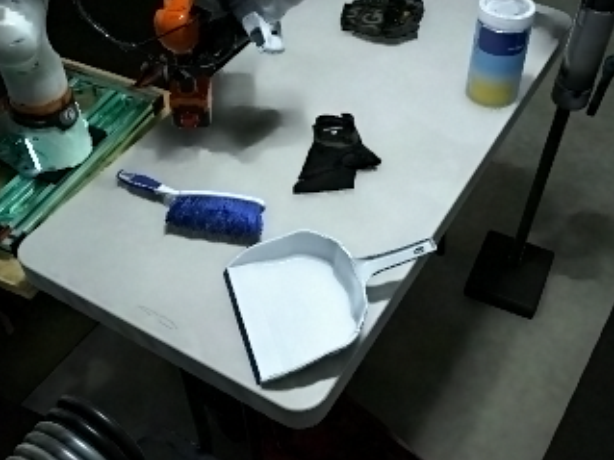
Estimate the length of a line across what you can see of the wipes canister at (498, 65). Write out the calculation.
True size ≈ 10.7 cm
Endpoints: (469, 61), (523, 70)
Size in pixels = √((523 − 469)² + (70 − 61)²) = 55 px
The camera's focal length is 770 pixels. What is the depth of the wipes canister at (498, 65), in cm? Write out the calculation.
Distance = focal length × true size / size in pixels = 770 × 10.7 / 55 = 149.8 cm
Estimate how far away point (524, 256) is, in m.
2.365
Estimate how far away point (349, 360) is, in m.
1.163
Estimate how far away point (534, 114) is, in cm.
292.3
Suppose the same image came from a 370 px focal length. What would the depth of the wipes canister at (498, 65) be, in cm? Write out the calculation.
Distance = focal length × true size / size in pixels = 370 × 10.7 / 55 = 72.0 cm
